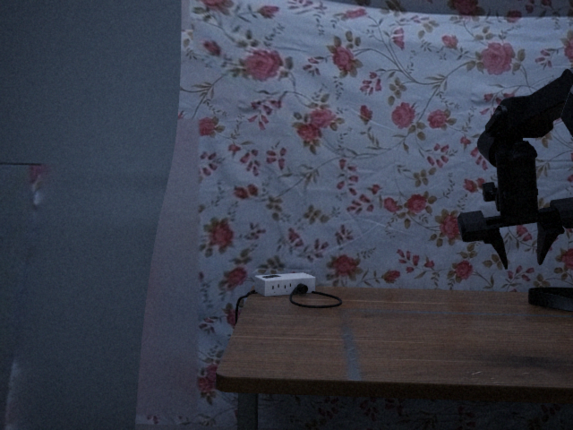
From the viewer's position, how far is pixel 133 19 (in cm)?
231.5

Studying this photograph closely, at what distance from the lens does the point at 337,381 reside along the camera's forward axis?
95.0 cm

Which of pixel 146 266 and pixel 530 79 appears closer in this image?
pixel 530 79

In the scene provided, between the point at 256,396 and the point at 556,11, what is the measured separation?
3.956 ft

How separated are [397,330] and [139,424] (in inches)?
34.10

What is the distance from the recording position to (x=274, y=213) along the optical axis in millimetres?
1665

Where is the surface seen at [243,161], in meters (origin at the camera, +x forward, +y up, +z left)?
(1.647, 0.138, 0.113)

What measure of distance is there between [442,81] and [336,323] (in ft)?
2.358

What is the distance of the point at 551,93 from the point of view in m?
0.812

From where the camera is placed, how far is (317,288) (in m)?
1.639

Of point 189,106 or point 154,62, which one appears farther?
point 154,62

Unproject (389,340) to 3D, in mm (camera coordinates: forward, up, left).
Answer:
(1169, -232, -189)

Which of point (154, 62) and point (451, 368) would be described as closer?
point (451, 368)

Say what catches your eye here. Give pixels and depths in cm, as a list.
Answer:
- black belt (564, 303): 144.8 cm
- white power box (294, 279): 155.3 cm

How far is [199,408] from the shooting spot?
173.3 cm

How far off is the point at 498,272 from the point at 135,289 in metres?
1.346

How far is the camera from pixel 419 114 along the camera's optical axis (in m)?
1.630

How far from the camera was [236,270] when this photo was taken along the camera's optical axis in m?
1.689
